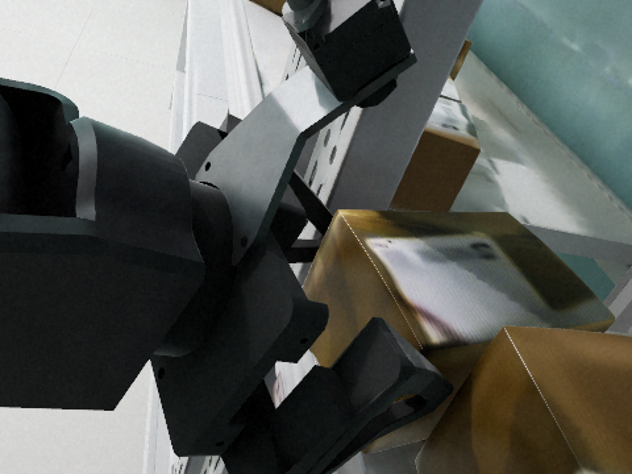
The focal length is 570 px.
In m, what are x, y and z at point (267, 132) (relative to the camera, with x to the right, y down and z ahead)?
(-0.014, -0.031, 0.170)

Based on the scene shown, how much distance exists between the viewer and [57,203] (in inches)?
5.78

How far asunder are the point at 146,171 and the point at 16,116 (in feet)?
0.166

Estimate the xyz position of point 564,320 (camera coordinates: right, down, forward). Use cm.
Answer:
(10.9, 3.7, 24.3)

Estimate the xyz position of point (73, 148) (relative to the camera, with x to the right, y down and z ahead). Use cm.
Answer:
(-6.2, -2.3, 14.8)

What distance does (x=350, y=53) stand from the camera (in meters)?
0.148

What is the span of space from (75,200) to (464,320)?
0.489 ft

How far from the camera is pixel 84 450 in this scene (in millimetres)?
1134

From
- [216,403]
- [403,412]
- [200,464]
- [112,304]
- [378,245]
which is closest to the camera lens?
[112,304]

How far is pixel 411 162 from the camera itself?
1.289 ft

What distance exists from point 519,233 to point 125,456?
1.076 metres

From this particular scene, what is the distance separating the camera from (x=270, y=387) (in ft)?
1.180

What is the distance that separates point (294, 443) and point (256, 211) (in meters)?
0.069

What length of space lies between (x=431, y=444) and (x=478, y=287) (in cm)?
6.8

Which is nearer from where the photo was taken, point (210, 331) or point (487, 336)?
point (210, 331)

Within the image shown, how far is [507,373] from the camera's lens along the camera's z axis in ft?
0.626

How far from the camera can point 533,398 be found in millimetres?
177

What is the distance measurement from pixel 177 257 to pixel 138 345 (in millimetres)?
28

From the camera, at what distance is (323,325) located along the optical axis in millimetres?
154

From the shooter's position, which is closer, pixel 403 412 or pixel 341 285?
pixel 403 412

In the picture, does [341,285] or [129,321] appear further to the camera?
[341,285]

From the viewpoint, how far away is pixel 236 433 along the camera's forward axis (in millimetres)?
171

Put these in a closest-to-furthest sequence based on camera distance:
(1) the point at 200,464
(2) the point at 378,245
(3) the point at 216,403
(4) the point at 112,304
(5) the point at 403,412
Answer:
(4) the point at 112,304, (3) the point at 216,403, (5) the point at 403,412, (2) the point at 378,245, (1) the point at 200,464
